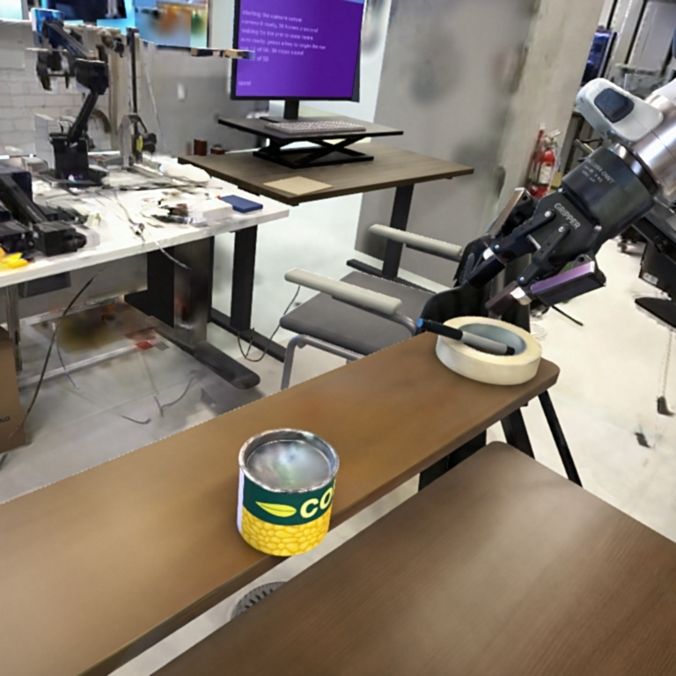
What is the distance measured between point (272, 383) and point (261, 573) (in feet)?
5.760

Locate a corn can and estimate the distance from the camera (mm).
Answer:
(294, 516), 385 mm

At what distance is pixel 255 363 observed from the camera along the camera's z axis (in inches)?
88.62

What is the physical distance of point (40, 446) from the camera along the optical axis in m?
1.701

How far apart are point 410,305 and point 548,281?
1123mm

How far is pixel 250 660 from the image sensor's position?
1.543ft

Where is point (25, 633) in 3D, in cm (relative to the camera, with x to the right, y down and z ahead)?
(-17.0, 16.1, 33.3)

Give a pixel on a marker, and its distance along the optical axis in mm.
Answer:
(494, 348), 675 mm

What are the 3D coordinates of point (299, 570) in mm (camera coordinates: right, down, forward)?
(-90, 547, 1437)

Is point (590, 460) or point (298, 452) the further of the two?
point (590, 460)

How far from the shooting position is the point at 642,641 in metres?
0.531

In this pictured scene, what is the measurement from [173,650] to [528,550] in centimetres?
90.1

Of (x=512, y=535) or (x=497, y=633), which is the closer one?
(x=497, y=633)

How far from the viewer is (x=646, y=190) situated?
1.739ft

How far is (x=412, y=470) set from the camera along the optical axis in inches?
19.83

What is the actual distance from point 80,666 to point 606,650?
1.392 feet

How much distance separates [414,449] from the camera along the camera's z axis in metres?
0.519

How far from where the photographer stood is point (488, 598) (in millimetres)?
551

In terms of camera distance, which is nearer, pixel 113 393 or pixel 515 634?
pixel 515 634
